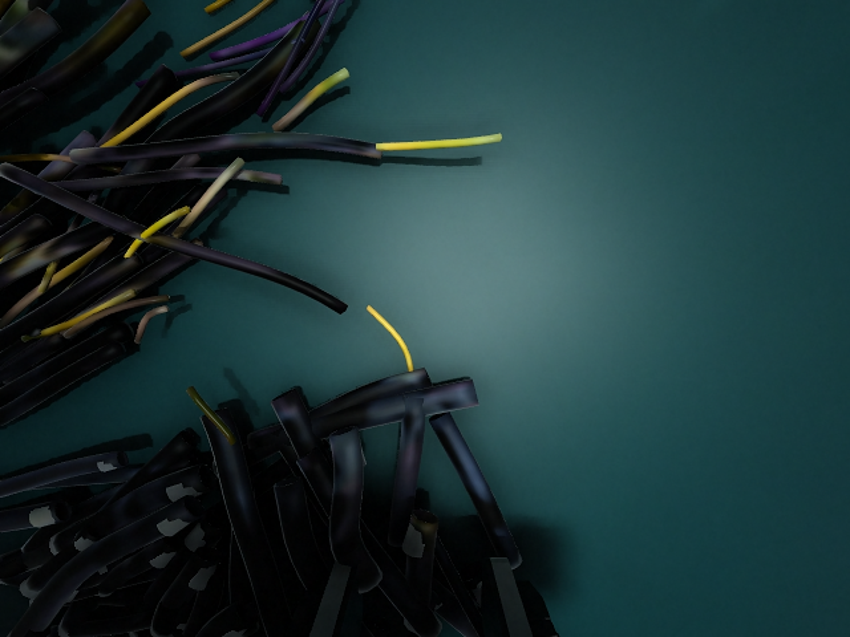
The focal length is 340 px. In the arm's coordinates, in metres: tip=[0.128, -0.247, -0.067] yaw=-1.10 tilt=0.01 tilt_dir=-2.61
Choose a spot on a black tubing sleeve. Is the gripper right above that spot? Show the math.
Black tubing sleeve: at (440, 421)
Going straight down, the gripper lands at: (422, 578)
Offset right in the picture ≈ 0.006 m
Offset up in the picture ≈ 0.044 m
Picture right, in the arm's axes = (cos(yaw), sin(yaw)) = (cos(-1.10), sin(-1.10)) = (0.454, -0.891)
Picture up, in the arm's axes = (-sin(yaw), cos(yaw)) = (0.891, 0.454)
Move = offset right · picture right + offset up · picture up = 0.006 · (0.454, -0.891) + 0.044 · (0.891, 0.454) = (0.042, 0.015) m
New position = tip + move = (0.128, -0.247) + (0.042, 0.015) = (0.170, -0.232) m
Length of the move = √(0.042² + 0.015²) = 0.045 m
Lined up (within 0.02 m)? 0.045 ≥ 0.02, so no
